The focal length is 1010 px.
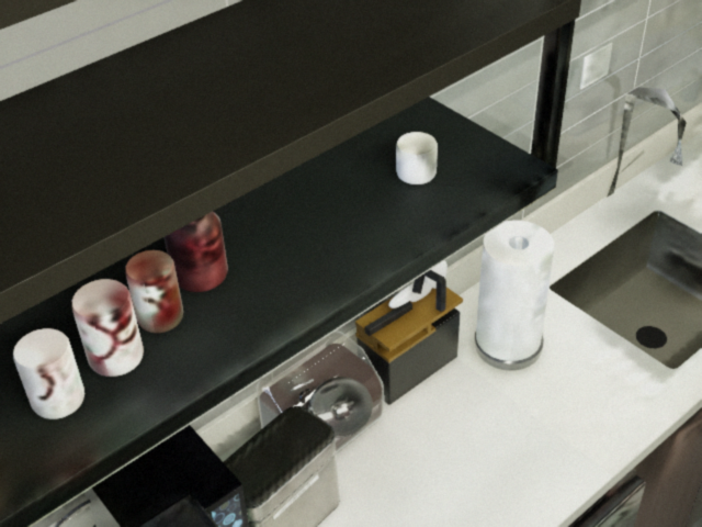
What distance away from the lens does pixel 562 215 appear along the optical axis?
2654 millimetres

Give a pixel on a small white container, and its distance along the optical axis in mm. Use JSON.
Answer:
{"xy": [419, 147], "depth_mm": 1752}

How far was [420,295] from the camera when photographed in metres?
2.205

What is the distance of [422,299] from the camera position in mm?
2217

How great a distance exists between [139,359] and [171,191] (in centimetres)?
35.0

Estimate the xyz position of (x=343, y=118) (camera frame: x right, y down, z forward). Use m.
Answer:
(-0.009, -0.194, 1.340)

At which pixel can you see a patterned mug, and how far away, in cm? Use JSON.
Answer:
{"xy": [56, 389], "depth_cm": 137.0}

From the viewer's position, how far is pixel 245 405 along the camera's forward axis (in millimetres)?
2122

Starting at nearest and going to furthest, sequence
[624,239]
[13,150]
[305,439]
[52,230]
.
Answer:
[52,230]
[13,150]
[305,439]
[624,239]

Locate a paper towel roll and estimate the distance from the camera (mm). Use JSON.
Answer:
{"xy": [522, 272], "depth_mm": 2106}

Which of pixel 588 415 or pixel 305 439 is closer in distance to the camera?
pixel 305 439

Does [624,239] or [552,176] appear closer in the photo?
[552,176]

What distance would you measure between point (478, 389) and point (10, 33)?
1326 mm

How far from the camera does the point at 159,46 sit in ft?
4.881

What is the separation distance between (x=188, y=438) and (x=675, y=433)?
1.150 m

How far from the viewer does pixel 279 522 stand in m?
1.889

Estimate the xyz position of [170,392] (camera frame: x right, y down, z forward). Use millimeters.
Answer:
(-258, 185, 1440)

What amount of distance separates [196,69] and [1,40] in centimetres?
26.4

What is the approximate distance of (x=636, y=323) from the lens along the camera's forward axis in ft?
8.800

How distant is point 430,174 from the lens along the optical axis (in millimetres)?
1773
